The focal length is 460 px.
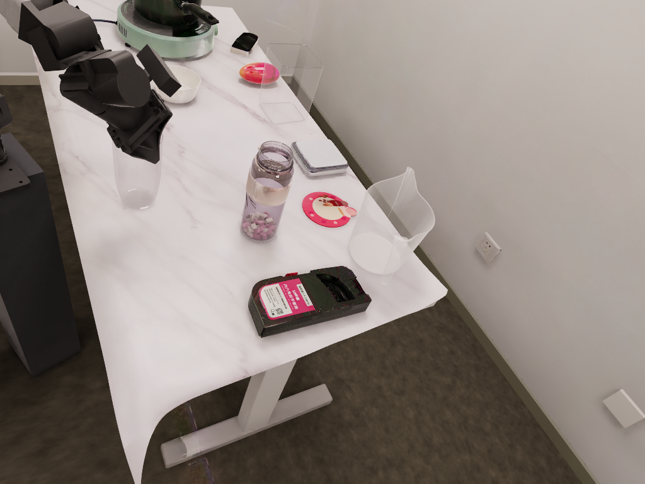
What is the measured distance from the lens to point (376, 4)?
2.064 m

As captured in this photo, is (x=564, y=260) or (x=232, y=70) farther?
(x=564, y=260)

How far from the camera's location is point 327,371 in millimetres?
1597

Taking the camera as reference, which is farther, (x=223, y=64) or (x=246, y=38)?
(x=246, y=38)

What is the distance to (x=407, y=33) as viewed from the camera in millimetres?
1933

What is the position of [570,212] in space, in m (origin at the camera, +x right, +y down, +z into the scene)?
(0.778, -0.094, 1.449)

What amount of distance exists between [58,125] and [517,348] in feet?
5.307

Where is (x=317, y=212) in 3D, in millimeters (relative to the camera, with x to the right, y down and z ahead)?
(-11, -67, 1042)

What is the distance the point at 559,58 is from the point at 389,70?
814 millimetres

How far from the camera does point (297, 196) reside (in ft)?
3.491

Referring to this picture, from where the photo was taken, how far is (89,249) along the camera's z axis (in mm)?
836

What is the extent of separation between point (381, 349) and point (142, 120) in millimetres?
1259

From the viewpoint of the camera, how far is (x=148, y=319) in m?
0.762

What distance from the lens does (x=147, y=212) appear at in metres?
0.913

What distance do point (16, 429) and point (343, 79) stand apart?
1.990 m

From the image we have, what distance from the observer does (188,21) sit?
130.7 cm

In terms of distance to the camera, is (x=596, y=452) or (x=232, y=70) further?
(x=596, y=452)
